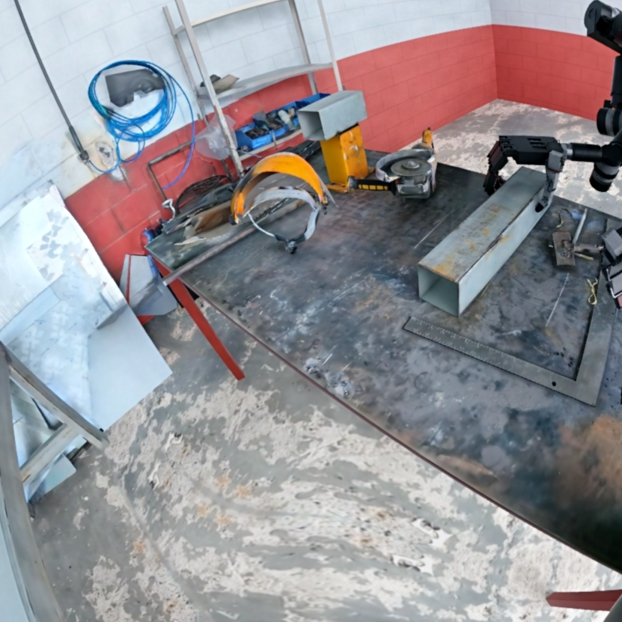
- Euclidean the grey rectangular tube at x=344, y=114–the metal bar at x=235, y=236: 0.508 metres
- Euclidean the steel framing square at x=590, y=366–the yellow face shield at x=283, y=180: 0.984 metres
- distance camera to the steel framing square at x=590, y=366: 0.538 metres
- sensor-to-yellow angle grinder at x=417, y=183 distance: 0.915 metres
- extra camera distance the metal bar at x=235, y=236 compared to the rusty welded hammer at x=562, y=243: 0.372 metres
